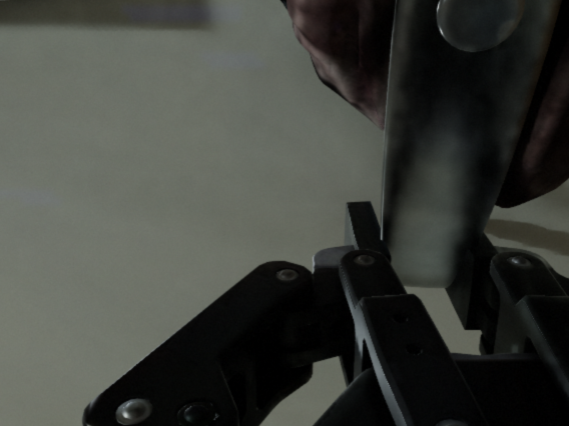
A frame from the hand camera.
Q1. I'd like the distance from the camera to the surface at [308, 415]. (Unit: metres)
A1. 0.351 metres.

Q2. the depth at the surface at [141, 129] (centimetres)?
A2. 20.2 centimetres.

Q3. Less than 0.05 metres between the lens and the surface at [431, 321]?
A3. No.

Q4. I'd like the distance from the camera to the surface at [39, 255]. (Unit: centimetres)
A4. 26.5 centimetres.

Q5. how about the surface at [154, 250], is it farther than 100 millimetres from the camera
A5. Yes.

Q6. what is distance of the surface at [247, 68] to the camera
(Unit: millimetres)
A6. 179 millimetres.

